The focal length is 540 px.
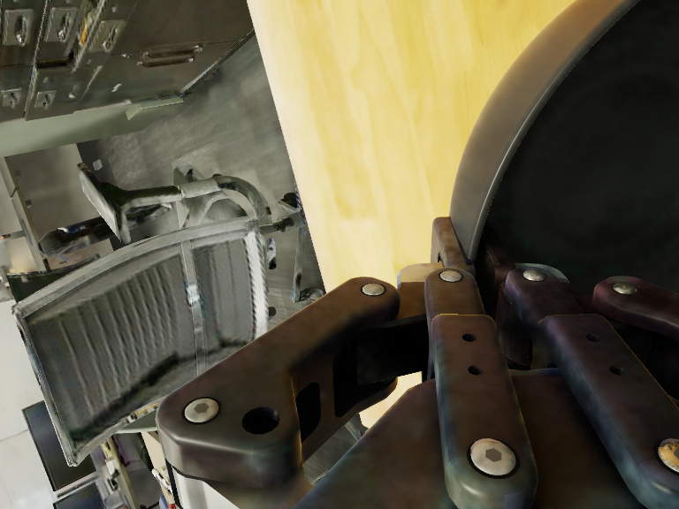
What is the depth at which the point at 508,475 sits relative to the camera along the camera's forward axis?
69 mm

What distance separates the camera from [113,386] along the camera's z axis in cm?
144.1

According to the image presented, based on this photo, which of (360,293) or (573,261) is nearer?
(360,293)

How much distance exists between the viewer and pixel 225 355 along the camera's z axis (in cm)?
164.9

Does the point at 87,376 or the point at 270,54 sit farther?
the point at 87,376

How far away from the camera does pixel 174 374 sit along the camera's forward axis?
157.3cm

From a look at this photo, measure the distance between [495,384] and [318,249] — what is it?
22.84 inches

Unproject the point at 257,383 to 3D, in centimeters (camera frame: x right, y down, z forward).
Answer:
(-1.4, 2.2, 9.3)

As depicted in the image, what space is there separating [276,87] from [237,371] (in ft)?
1.875

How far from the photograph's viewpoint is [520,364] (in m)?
0.129

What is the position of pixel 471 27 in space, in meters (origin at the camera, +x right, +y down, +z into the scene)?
(0.094, -0.162, 0.384)

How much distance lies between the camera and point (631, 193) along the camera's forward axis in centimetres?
21.3

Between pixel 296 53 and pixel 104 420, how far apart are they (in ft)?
4.149

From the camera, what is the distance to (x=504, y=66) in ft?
1.222

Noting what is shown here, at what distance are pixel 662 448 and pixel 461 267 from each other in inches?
2.66

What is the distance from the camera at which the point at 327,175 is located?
23.42 inches

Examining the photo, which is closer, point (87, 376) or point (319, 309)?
point (319, 309)
